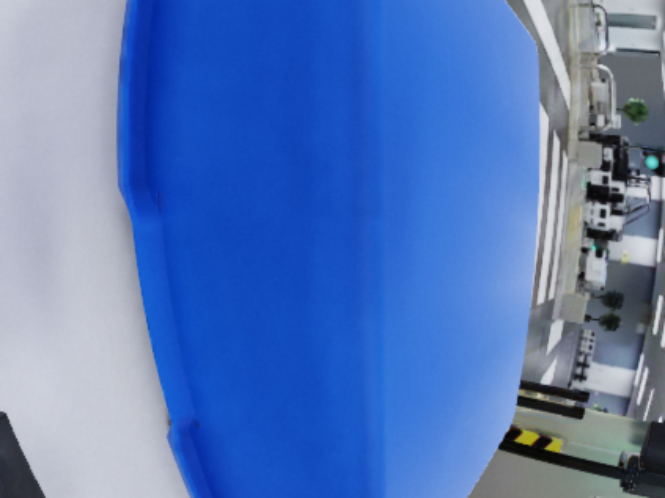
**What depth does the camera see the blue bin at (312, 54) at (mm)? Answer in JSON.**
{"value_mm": 86}

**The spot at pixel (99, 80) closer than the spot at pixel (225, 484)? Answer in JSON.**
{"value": true}

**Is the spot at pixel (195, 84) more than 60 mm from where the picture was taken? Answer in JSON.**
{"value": true}

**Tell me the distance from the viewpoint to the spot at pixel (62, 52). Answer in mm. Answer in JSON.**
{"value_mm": 95}

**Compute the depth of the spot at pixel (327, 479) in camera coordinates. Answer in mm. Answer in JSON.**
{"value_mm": 109}

